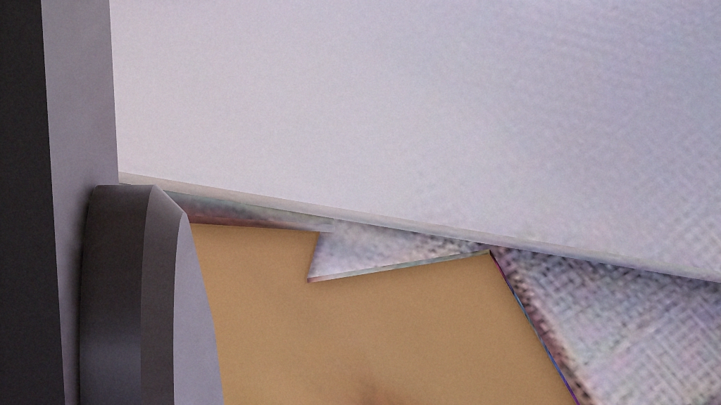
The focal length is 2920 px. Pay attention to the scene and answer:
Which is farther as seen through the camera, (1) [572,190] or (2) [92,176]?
(1) [572,190]

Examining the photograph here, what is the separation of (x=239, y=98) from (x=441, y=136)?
44 millimetres

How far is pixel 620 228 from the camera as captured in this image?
1.959ft

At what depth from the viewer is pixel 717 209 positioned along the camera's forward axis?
0.599 m

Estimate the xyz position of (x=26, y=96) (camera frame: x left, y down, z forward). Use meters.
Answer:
(0.031, -0.010, 0.269)

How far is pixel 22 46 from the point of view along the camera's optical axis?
267 mm

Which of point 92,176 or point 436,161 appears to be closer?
point 92,176

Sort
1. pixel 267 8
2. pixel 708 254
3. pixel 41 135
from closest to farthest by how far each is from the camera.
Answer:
1. pixel 41 135
2. pixel 708 254
3. pixel 267 8

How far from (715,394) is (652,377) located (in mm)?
13

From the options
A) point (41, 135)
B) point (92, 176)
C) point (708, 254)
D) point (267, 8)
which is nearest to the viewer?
point (41, 135)

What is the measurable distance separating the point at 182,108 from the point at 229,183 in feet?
0.074

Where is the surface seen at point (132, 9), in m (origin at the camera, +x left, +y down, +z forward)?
(0.049, -0.042, 0.634)

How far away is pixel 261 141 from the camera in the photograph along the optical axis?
0.612m

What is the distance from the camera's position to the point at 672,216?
0.599 m

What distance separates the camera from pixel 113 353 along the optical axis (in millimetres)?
288

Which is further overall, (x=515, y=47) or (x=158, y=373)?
(x=515, y=47)

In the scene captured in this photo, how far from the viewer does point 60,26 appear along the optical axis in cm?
28.0

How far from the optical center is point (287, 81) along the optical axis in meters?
0.621

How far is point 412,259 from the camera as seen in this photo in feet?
1.978

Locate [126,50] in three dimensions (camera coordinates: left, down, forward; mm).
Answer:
(50, -33, 627)

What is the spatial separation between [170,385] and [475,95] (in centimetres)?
33.3

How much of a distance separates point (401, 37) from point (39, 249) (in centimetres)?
35.9
